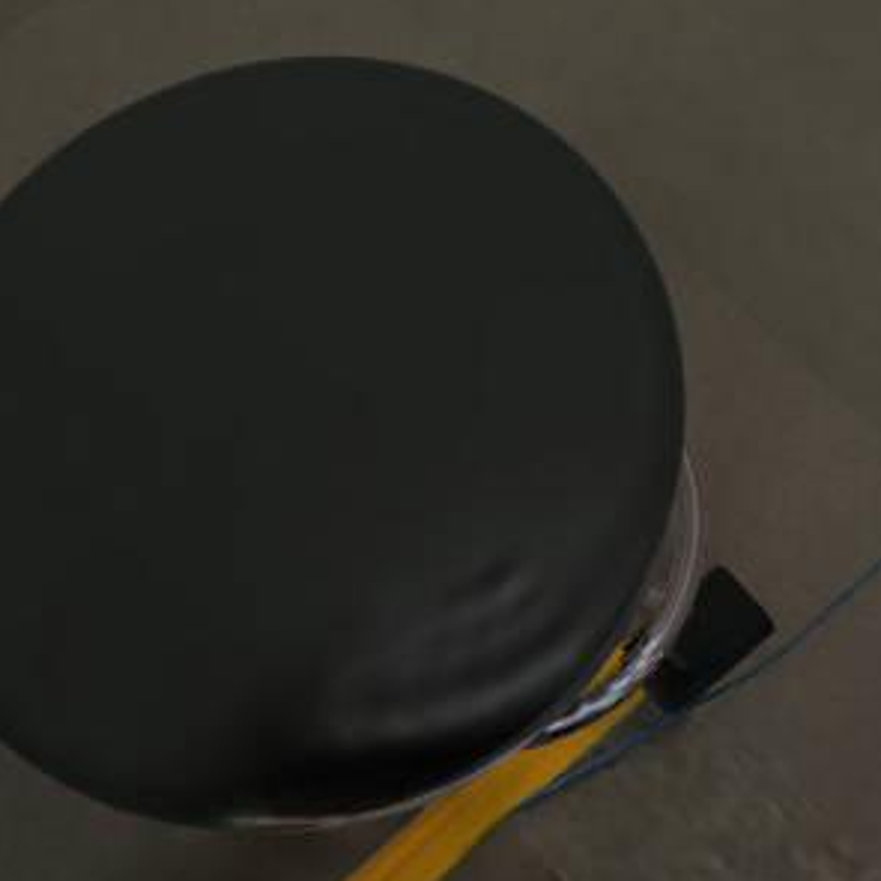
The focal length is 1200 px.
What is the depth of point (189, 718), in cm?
40.3
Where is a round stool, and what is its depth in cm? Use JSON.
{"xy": [398, 303], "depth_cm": 45.1}
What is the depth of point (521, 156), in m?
0.479
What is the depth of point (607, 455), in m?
0.427
